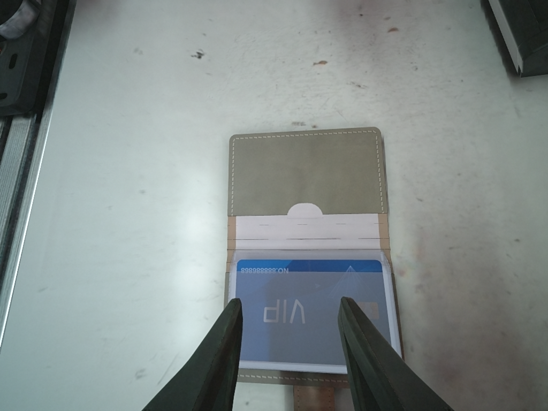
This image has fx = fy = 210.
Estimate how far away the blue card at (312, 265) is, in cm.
12.5
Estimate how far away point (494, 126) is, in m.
0.14
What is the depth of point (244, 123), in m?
0.16
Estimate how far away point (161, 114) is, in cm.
17.2
